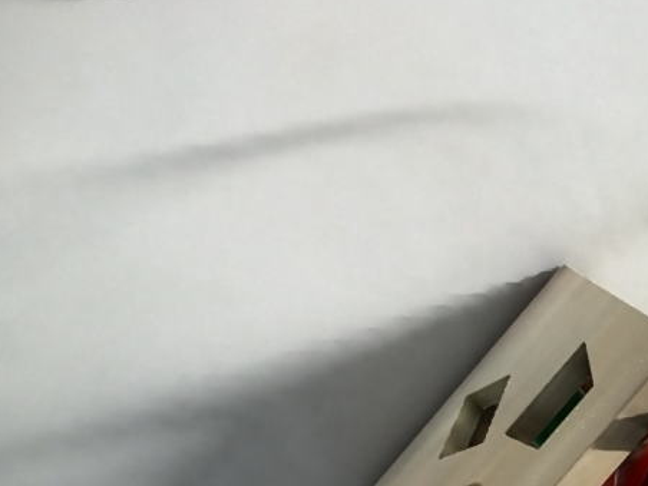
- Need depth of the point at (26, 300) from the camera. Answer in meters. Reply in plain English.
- The depth of the point at (26, 300) is 0.36 m.
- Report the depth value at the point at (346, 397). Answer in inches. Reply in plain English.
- From the lens, the point at (346, 397) is about 14 in away.
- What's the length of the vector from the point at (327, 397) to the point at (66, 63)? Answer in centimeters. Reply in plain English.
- From the point at (327, 397) to the point at (66, 63) it is 19 cm.
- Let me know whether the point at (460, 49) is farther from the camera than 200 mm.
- Yes
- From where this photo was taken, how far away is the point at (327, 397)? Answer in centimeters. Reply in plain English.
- Relative to the camera, the point at (327, 397) sits at a depth of 36 cm.
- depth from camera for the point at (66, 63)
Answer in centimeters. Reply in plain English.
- The point at (66, 63) is at a depth of 34 cm.
